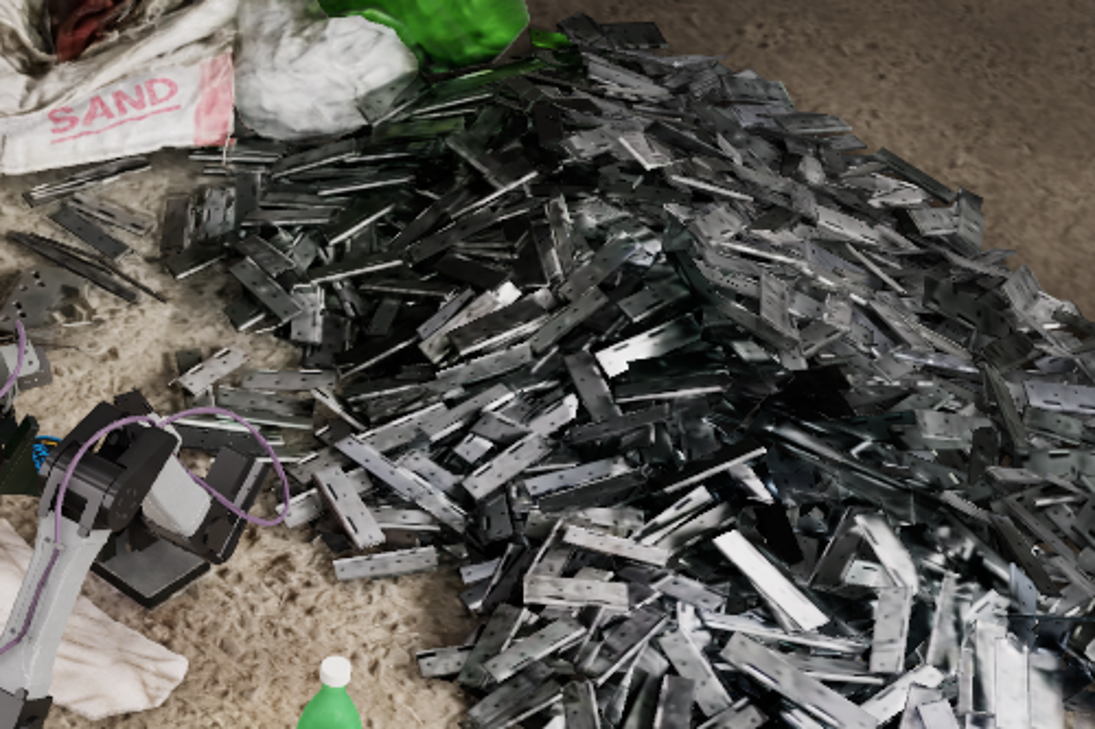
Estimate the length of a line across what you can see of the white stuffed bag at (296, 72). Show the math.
Real size: about 25.6 cm
Edge pixels: (229, 72), (417, 72)
Size in pixels = 417 - 229 = 188 px
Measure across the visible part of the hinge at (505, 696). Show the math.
Real size: about 11.0 cm
Edge pixels: (471, 720), (550, 667)
Size in pixels = sqrt((550 - 471)^2 + (720 - 667)^2) = 95 px
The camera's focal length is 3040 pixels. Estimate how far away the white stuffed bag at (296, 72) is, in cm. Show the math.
Depth = focal length * real size / size in pixels = 3040 * 25.6 / 188 = 414.0 cm
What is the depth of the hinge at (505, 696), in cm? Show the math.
Depth = focal length * real size / size in pixels = 3040 * 11.0 / 95 = 352.0 cm
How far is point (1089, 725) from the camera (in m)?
3.505
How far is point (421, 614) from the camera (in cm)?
354.2
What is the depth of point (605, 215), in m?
3.922
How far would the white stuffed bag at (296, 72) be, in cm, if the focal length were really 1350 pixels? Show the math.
Depth = focal length * real size / size in pixels = 1350 * 25.6 / 188 = 183.8 cm
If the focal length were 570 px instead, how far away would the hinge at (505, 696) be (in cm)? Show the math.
Depth = focal length * real size / size in pixels = 570 * 11.0 / 95 = 66.0 cm
